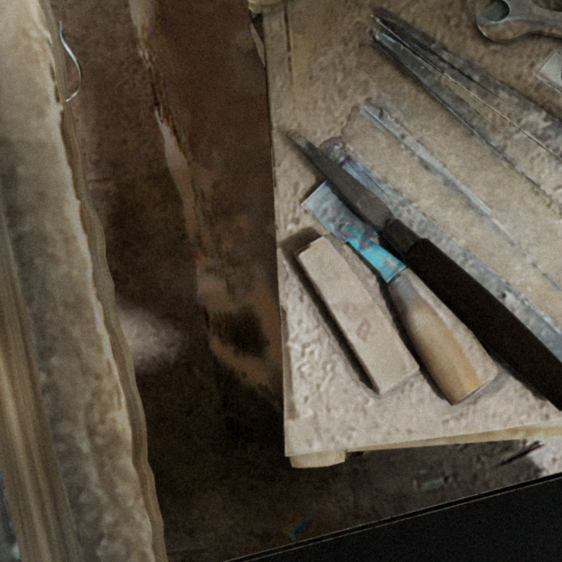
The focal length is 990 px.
> Find the distance between pixel x=439, y=538 and the camera.
Approx. 78.2 cm.
> Need depth of the long dark handled chisel near x=528, y=347 from the camera.
Approx. 74.3 cm.
> From the camera, how far is the pale beige block near x=351, y=298?
Approx. 78.6 cm.
